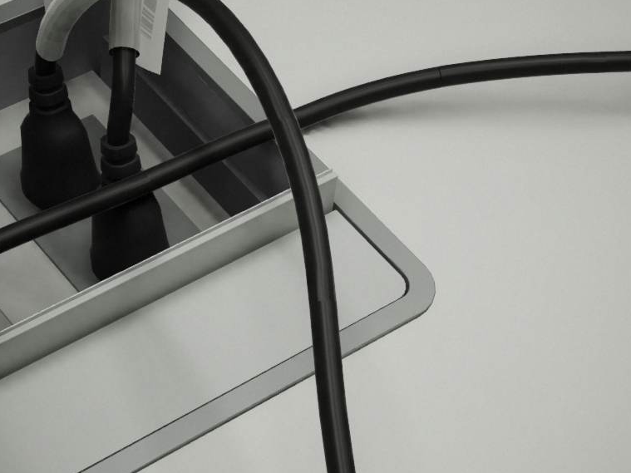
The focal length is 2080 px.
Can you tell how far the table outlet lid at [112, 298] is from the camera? 21.1 in
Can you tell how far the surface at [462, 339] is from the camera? 21.8 in
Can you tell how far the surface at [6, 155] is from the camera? 24.6 in
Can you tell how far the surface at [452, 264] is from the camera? 22.5 in
